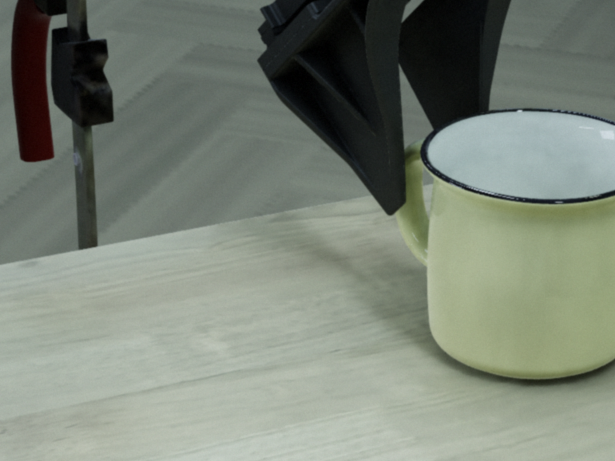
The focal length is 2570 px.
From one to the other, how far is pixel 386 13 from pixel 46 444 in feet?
0.73

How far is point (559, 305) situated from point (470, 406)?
0.05 m

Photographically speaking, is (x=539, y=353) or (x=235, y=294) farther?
(x=235, y=294)

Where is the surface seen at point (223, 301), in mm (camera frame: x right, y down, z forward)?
(-36, 31, 1113)

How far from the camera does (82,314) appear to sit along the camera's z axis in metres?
1.10

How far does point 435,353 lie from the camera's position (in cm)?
106.8

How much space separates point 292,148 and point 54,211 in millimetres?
327

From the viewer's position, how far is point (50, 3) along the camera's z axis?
137.6 centimetres

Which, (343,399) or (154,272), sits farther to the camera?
(154,272)

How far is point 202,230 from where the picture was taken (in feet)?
3.87

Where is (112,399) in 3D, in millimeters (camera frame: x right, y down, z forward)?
(-78, 68, 1031)

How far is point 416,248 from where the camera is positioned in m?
1.10

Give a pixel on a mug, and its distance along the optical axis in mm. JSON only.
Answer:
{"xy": [556, 261], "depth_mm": 1014}

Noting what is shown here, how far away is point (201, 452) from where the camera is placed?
992mm

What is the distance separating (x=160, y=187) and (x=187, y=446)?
6.524ft

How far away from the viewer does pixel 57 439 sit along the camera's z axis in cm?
100.2

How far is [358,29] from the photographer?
1.07 m

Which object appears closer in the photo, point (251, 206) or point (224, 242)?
point (224, 242)
